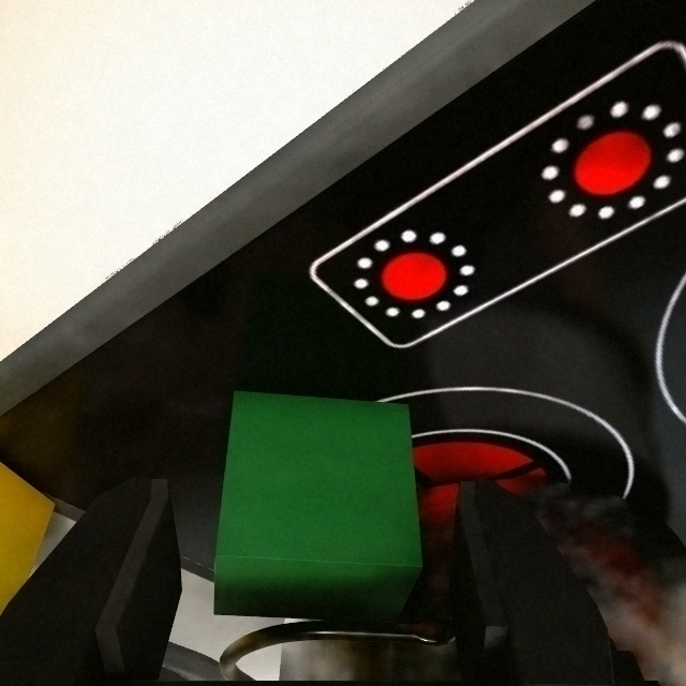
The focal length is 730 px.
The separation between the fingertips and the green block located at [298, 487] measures 0.8 centimeters.
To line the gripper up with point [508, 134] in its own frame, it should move 3.0 centimeters right and 7.0 centimeters up.
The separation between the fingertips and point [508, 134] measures 7.6 centimeters.
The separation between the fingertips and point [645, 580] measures 7.6 centimeters.
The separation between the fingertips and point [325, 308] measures 4.0 centimeters.
